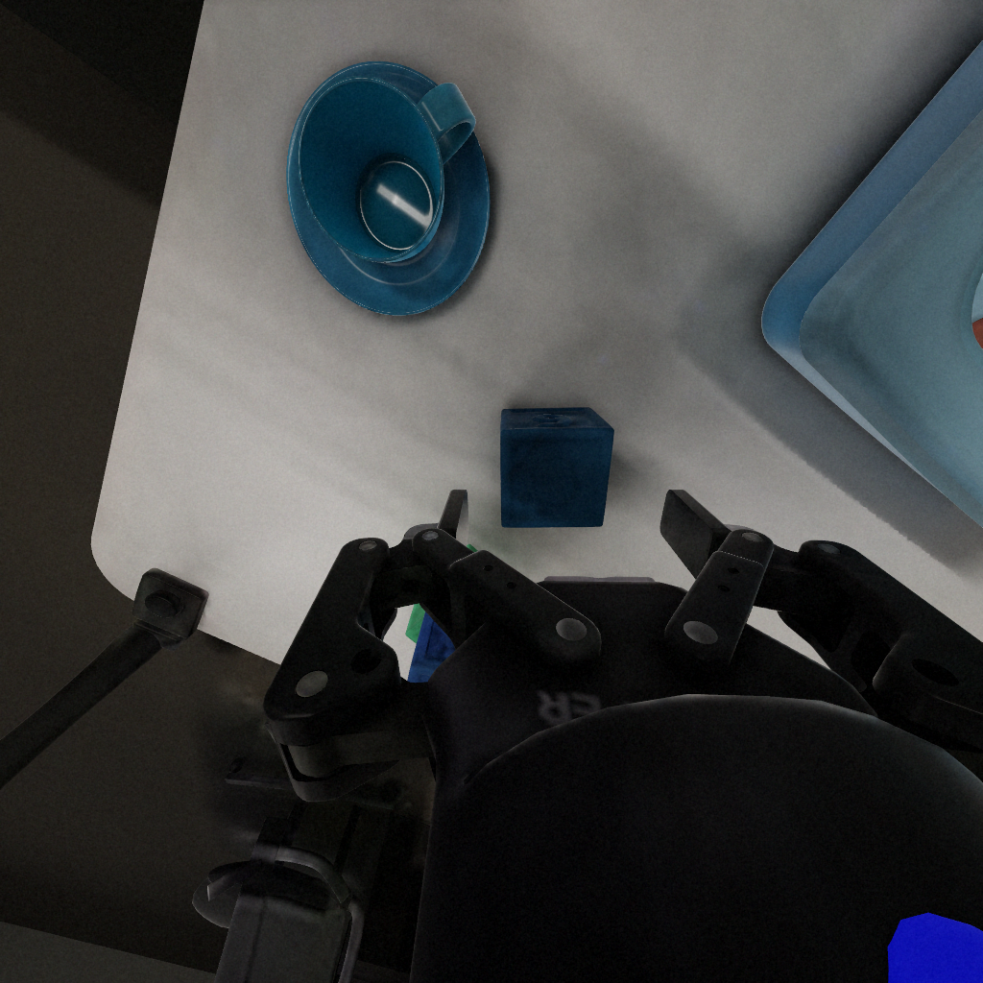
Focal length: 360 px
Query: How does the arm need to move the fingertips, in the gripper frame, to reach pixel column 655, row 302? Round it.
Result: right: 5cm / up: 9cm / forward: 7cm
Query: What move in the plane normal to the approach direction makes the tool tip face the blue mug at column 382, row 174 head-on? Round it.
Result: left: 9cm / up: 14cm
Query: Measure the sideways offset of pixel column 251, row 236 from the jaws. Round it.
Result: left: 16cm
Query: Tell me the distance from the viewpoint to the blue mug at column 382, row 174. Round it.
Result: 17cm
Query: Give me the side offset to pixel column 181, row 327, measured from the fingertips. Round it.
Result: left: 21cm
Query: Is pixel column 251, row 236 still farther away than 3cm along the line the tool tip is pointing?
Result: yes
